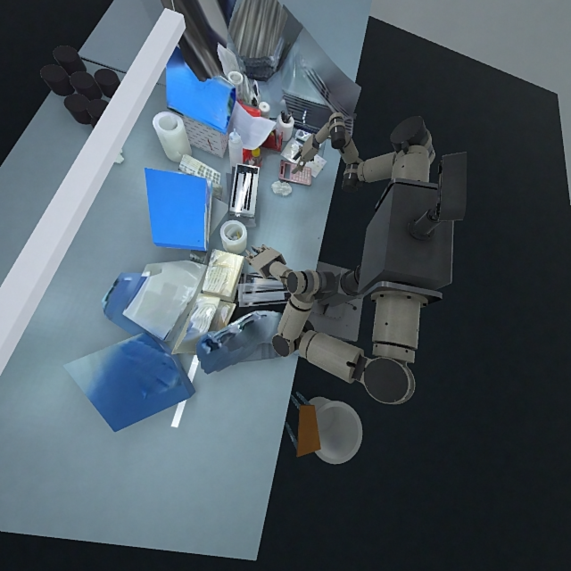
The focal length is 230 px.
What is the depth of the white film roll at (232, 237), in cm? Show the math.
True span ≈ 10.7 cm
Edge pixels: (221, 237), (247, 237)
Apparent span = 247 − 221 = 26 px
Depth = focal length × true span ÷ apparent span = 230 × 10.7 ÷ 26 = 94.7 cm
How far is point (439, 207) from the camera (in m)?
0.469
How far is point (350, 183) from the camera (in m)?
1.091
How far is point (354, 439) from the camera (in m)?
1.406
